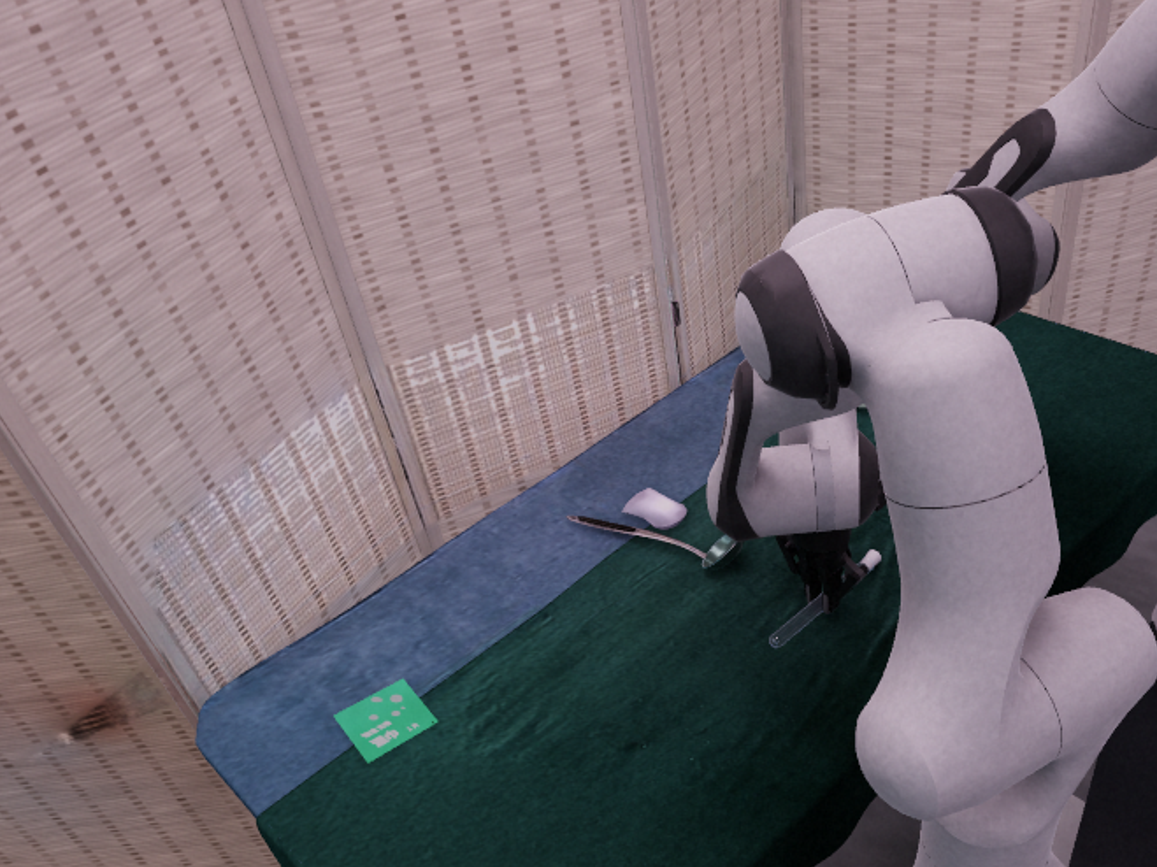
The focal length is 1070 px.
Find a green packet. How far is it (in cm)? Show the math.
Position in the image: (378, 729)
Edge pixels: (351, 739), (419, 699)
Apparent size = √((419 - 351)² + (739 - 699)²) = 79 px
True size ≈ 9.8 cm
Depth = focal length × true size / apparent size = 1070 × 9.8 / 79 = 132.7 cm
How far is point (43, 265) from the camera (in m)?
1.148
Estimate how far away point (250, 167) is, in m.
1.352
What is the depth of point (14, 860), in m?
1.737
